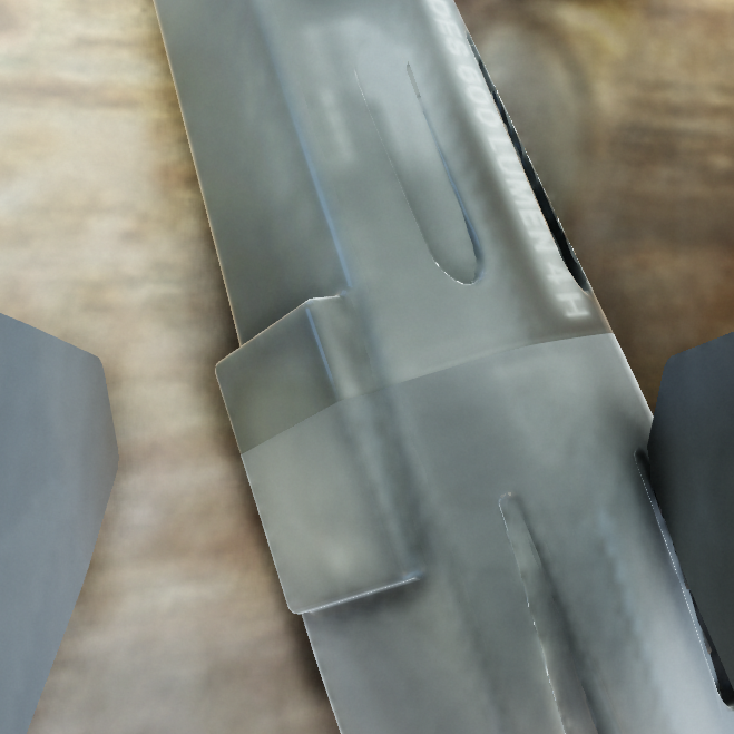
**Question:** How far back from the lens is pixel (192, 168)? Answer in millimetres. Don't use digits.
**Answer:** One hundred fifteen millimetres

**Question:** please estimate depth for pixel (110, 444)
Answer in millimetres. Don't use digits.
**Answer:** Eighty-seven millimetres

**Question:** Is the separation between pixel (197, 28) and the camera under 160 millimetres?
**Answer:** Yes

**Question:** Where along the depth axis is pixel (676, 590), counting from the camera? Answer in millimetres. Don't use digits.
**Answer:** Eighty-four millimetres

**Question:** Using depth, how far is pixel (707, 497) from pixel (170, 722)? Answer in millimetres. Don't use digits.
**Answer:** Fifty-nine millimetres

**Question:** What's the as-the-crow-flies distance from pixel (197, 28) to pixel (192, 168)? Answer in millimetres. Don't use digits.
**Answer:** Twenty-one millimetres

**Question:** Depth to pixel (170, 722), please. Answer in millimetres. Don't use digits.
**Answer:** One hundred two millimetres

